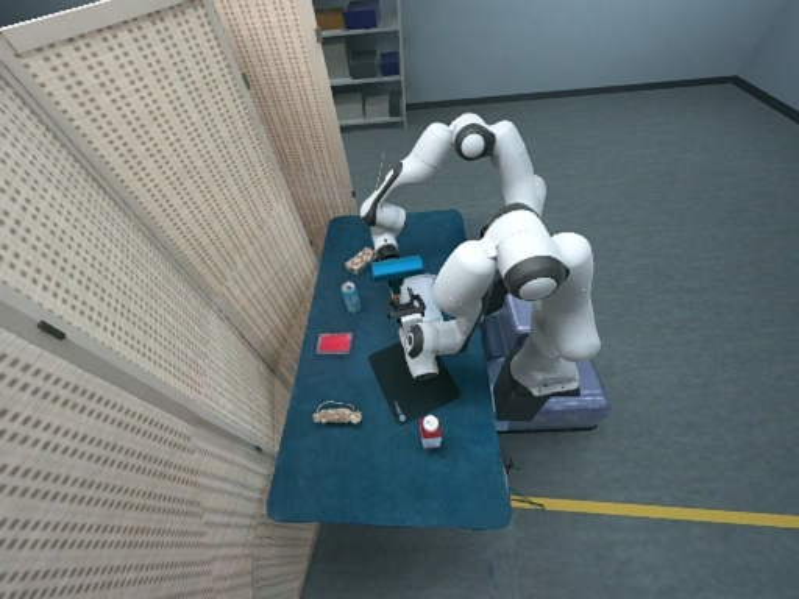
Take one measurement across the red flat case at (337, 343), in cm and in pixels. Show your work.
Actual size ≈ 13.1 cm
Opposite edges: (318, 343), (351, 343)
Size in pixels = 351 - 318 = 33 px
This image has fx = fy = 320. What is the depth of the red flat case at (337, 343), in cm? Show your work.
Depth = focal length * actual size / size in pixels = 320 * 13.1 / 33 = 127.0 cm
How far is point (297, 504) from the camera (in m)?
0.959
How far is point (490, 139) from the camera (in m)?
0.962
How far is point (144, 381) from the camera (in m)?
0.597
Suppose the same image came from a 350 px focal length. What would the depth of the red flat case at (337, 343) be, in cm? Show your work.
Depth = focal length * actual size / size in pixels = 350 * 13.1 / 33 = 138.9 cm
